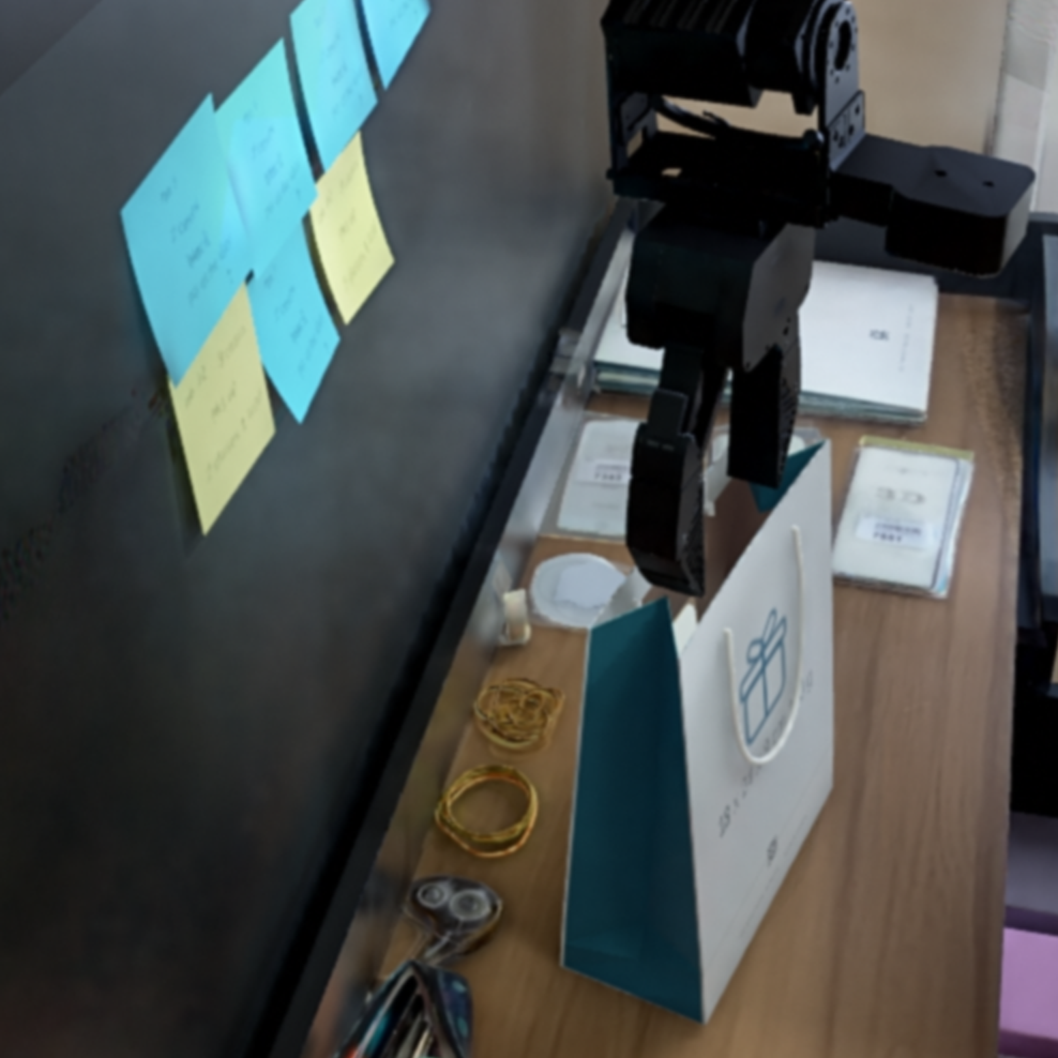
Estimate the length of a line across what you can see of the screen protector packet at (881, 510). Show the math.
Physical span ≈ 6.8 cm
Edges: (846, 502), (945, 526)
Span in the image = √((945 − 846)² + (526 − 502)²) = 102 px
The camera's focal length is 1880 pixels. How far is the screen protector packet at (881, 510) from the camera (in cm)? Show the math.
Depth = focal length × physical span / span in the image = 1880 × 6.8 / 102 = 125.3 cm
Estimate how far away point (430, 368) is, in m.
1.087
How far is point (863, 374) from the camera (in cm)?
138.7
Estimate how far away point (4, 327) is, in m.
0.595
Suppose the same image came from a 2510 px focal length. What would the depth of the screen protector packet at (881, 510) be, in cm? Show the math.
Depth = focal length × physical span / span in the image = 2510 × 6.8 / 102 = 167.3 cm
